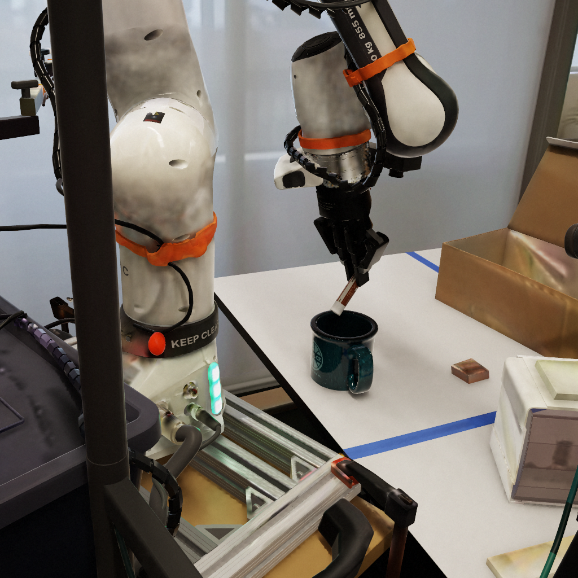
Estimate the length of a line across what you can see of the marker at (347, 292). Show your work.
Real size ≈ 5.6 cm
Endpoints: (334, 312), (355, 281)
Apparent size = √((355 - 334)² + (312 - 281)²) = 37 px
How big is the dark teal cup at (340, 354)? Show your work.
Real size ≈ 13.1 cm
Endpoints: (337, 390), (345, 310)
Apparent size = √((345 - 337)² + (390 - 310)²) = 80 px
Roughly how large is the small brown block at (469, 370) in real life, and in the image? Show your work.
Real size ≈ 4.9 cm
Endpoints: (454, 375), (484, 367)
Apparent size = √((484 - 454)² + (375 - 367)²) = 31 px
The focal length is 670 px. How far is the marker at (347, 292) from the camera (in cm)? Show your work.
Distance from the camera = focal length · real size / apparent size = 670 · 5.6 / 37 = 101.4 cm
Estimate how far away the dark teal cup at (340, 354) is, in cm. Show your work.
Distance from the camera = focal length · real size / apparent size = 670 · 13.1 / 80 = 109.7 cm
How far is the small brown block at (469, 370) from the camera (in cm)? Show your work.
Distance from the camera = focal length · real size / apparent size = 670 · 4.9 / 31 = 105.9 cm
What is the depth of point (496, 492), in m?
0.83
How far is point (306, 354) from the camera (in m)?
1.12
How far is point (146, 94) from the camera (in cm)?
72.2
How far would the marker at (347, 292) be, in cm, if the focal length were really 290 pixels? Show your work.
Distance from the camera = focal length · real size / apparent size = 290 · 5.6 / 37 = 43.9 cm
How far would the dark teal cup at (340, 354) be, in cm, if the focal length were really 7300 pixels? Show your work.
Distance from the camera = focal length · real size / apparent size = 7300 · 13.1 / 80 = 1195.4 cm
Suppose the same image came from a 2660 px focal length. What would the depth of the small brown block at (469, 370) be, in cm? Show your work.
Distance from the camera = focal length · real size / apparent size = 2660 · 4.9 / 31 = 420.5 cm
